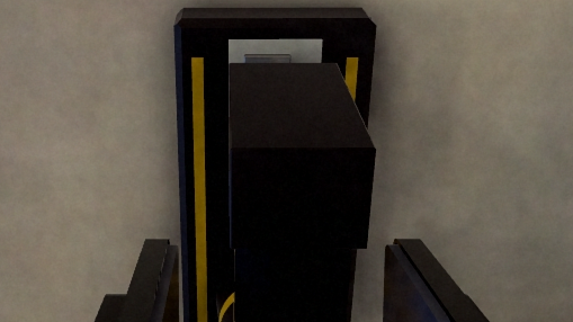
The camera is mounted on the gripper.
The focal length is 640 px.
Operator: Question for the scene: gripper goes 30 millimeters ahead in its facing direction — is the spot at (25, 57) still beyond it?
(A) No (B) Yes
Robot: B
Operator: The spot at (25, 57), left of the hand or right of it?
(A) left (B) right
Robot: A
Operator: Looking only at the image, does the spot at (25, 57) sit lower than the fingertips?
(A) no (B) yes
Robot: A
